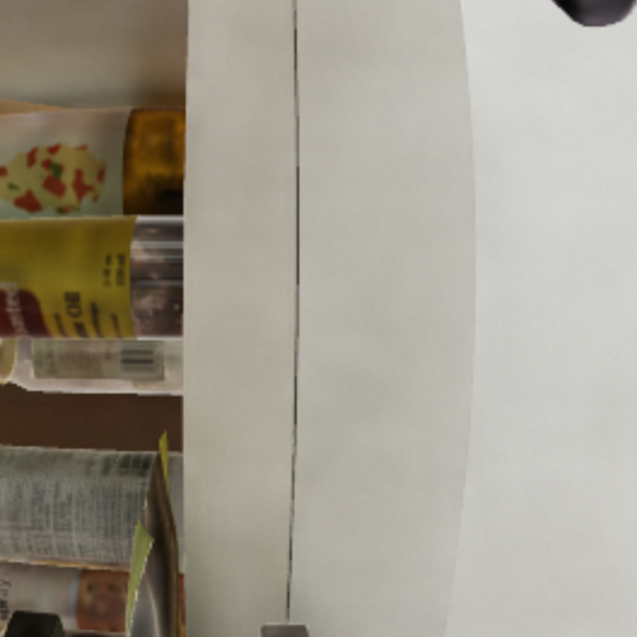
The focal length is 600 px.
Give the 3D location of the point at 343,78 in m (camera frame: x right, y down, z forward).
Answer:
(0.005, -0.041, 0.098)

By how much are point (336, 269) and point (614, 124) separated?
446mm

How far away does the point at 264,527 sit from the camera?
0.323 ft

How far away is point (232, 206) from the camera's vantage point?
9.6cm

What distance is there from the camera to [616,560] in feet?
1.491

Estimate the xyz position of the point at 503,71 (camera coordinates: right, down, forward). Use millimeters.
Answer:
(148, -189, 424)

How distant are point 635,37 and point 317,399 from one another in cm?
51.8

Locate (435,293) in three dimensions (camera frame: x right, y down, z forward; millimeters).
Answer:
(20, -4, 102)

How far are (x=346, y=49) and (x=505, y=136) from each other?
1.201 feet

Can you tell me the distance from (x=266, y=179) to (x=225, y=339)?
2.7 centimetres

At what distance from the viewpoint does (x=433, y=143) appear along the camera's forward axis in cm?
10.1

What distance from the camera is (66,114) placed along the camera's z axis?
0.880 ft

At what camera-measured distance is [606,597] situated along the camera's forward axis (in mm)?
455

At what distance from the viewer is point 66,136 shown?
0.257 m

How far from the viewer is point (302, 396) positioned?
9.9 centimetres

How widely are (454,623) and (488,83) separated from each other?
16.59 inches

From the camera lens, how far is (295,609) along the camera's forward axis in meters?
0.100
